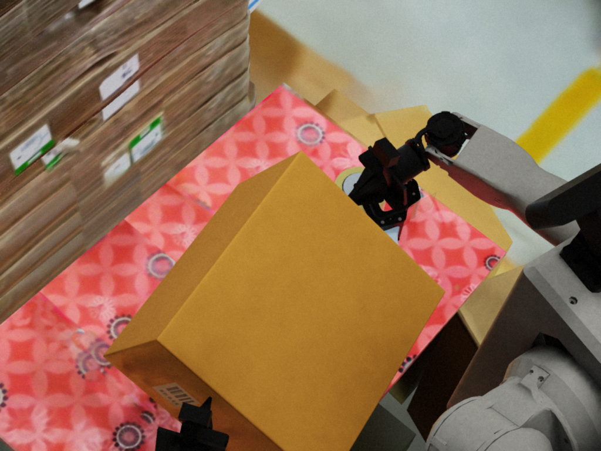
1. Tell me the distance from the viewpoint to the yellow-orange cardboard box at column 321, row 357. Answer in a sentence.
The camera is 165 cm from the yellow-orange cardboard box at column 321, row 357.
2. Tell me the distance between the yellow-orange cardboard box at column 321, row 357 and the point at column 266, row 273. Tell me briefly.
Approximately 16 cm.
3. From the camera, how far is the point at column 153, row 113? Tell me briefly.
213 cm or so.
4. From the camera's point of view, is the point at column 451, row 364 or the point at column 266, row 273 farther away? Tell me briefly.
Farther: the point at column 451, row 364
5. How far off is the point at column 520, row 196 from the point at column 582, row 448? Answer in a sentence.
I get 68 cm.
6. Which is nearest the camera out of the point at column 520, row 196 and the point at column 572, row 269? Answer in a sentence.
The point at column 572, row 269 is closest.
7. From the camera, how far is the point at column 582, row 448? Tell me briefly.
Roughly 113 cm from the viewpoint.
